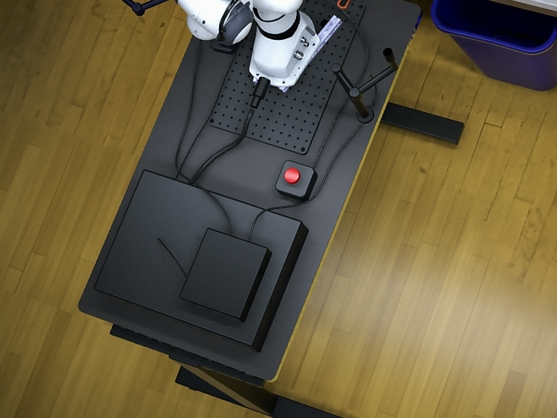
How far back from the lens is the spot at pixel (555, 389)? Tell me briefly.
About 5.06 m from the camera.
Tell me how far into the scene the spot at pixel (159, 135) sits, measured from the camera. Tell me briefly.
Depth: 4.66 m.
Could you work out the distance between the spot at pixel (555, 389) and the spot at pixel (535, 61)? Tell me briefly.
Just about 0.99 m.
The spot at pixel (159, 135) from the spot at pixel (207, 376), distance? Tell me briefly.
Roughly 0.68 m in a straight line.
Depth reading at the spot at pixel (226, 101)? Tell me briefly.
Roughly 4.62 m from the viewpoint.
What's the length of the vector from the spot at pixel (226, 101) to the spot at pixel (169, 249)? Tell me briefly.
Estimated: 0.46 m.
